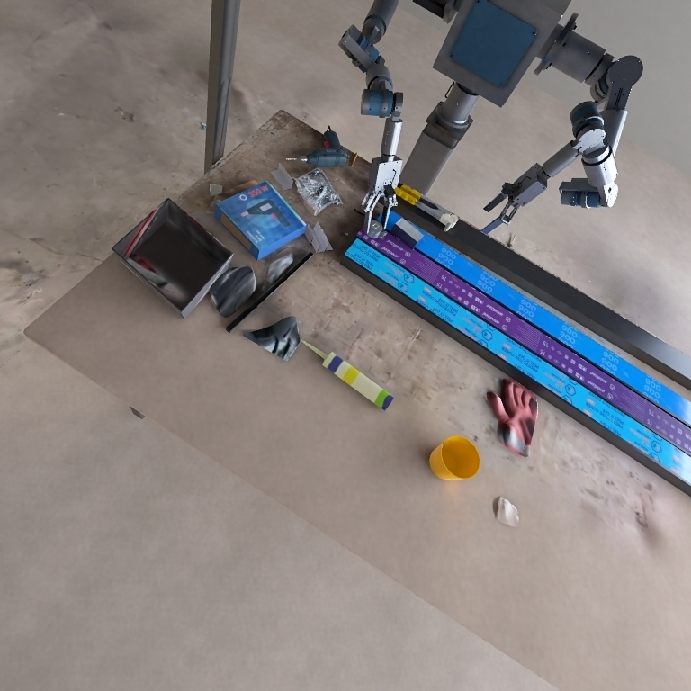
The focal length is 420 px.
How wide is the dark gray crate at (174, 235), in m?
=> It measures about 0.26 metres.
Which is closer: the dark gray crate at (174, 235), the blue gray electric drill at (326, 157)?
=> Closer: the dark gray crate
